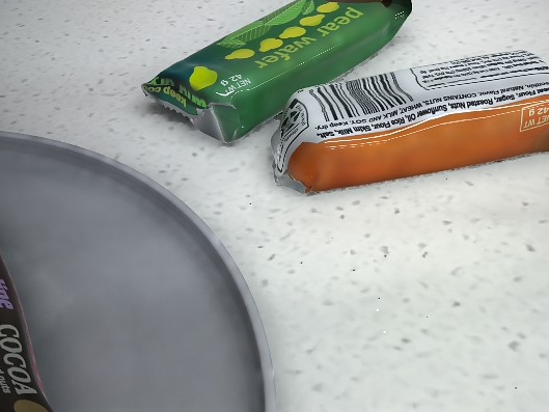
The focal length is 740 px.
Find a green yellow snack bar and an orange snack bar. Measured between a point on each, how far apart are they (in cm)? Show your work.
Green yellow snack bar: at (335, 28), depth ~ 31.6 cm
Orange snack bar: at (399, 127), depth ~ 25.9 cm
Difference in the image plane ~ 5.2 cm
Depth difference = 31.6 - 25.9 = 5.7 cm
Straight-line distance = sqrt(difference in the image plane**2 + depth difference**2) = sqrt(5.2**2 + 5.7**2) = 7.7 cm
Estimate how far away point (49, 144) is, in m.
0.263
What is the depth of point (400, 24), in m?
0.338
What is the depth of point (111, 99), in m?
0.318
